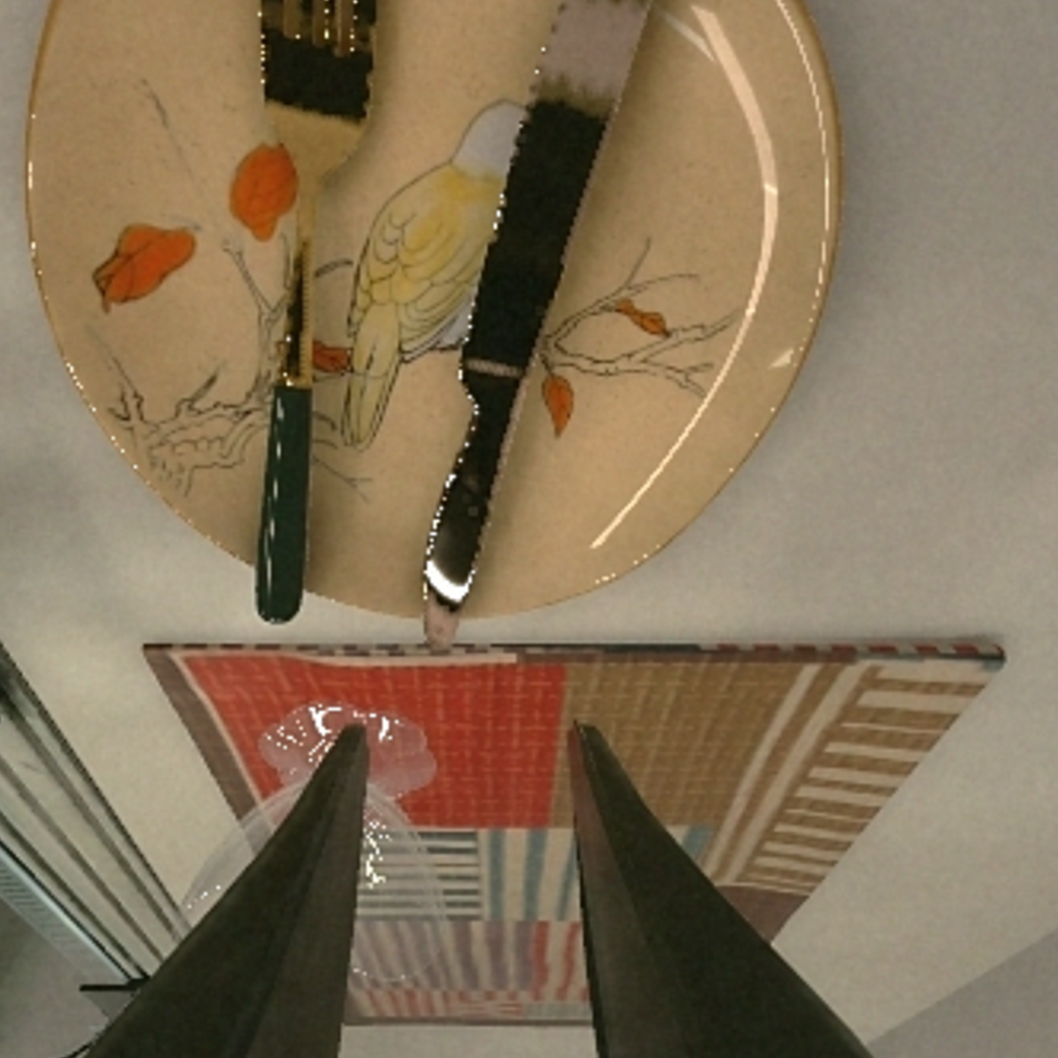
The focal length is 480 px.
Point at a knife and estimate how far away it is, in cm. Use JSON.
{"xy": [568, 151], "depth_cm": 10.3}
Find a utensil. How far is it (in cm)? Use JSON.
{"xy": [294, 71], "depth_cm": 10.8}
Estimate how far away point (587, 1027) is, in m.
0.526
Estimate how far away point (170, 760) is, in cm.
28.0
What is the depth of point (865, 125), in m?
0.126
